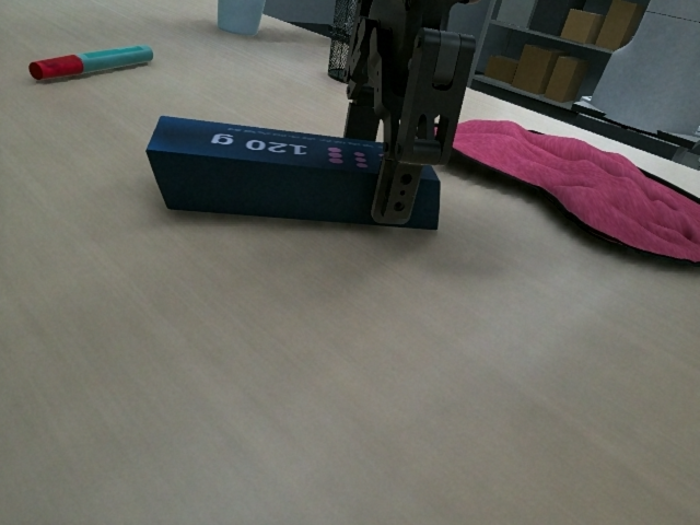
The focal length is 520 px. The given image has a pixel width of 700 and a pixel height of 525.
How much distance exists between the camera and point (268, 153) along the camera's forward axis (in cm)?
28.0

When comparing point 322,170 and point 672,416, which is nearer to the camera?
point 672,416

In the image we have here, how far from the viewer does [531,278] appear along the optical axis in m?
0.291

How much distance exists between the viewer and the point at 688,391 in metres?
0.228

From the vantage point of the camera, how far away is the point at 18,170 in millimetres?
286

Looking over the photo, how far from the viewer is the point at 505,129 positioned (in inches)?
18.80

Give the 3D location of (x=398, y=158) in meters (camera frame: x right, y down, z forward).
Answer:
(0.023, -0.050, 0.248)

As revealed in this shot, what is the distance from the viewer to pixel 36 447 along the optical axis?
0.147 metres

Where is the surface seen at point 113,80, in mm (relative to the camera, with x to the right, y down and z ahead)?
(-211, -163, 461)

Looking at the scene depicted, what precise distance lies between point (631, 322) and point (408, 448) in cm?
16.4

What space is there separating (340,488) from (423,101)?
165 millimetres

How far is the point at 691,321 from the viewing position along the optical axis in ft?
0.929

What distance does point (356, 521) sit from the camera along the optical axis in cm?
14.7

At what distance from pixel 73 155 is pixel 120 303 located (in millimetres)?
155

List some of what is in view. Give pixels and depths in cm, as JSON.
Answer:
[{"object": "dark blue box", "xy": [310, 183], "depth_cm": 28.1}, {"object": "black mesh pen holder", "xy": [335, 76], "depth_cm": 63.0}]

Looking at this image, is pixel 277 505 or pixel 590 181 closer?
pixel 277 505

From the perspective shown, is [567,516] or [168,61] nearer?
[567,516]

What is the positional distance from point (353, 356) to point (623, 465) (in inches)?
4.11
